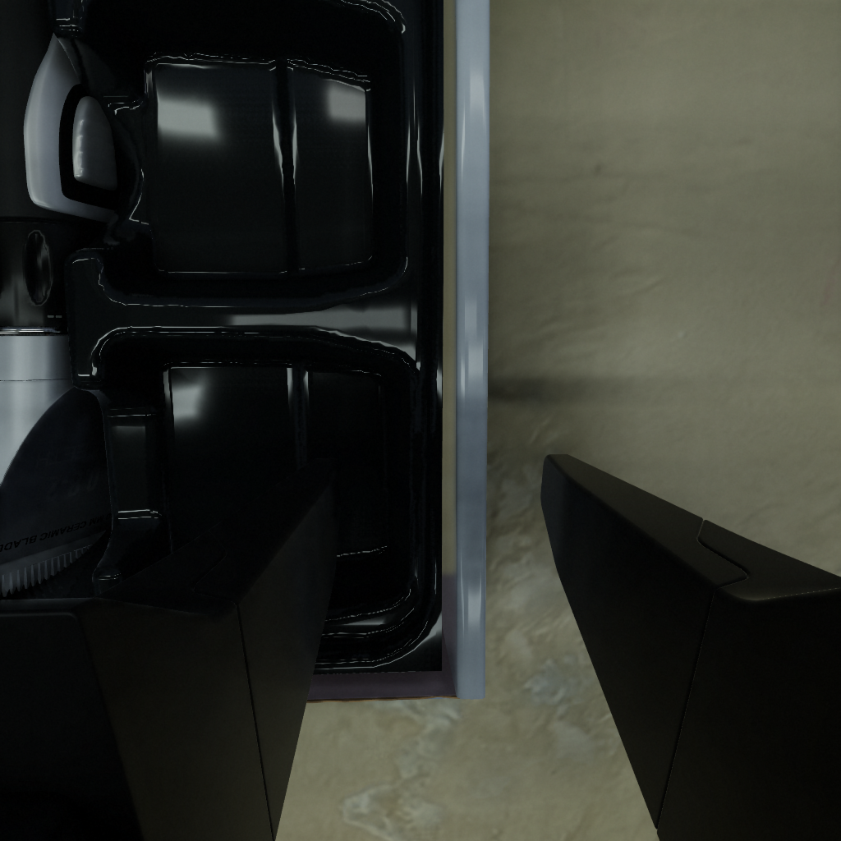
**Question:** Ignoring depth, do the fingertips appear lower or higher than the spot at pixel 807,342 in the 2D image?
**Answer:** The fingertips are lower in the 2D image.

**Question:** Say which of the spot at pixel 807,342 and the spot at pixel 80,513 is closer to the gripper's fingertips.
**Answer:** The spot at pixel 80,513 is the closer one.

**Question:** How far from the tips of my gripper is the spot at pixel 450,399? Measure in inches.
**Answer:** Close to 1.0 inches.

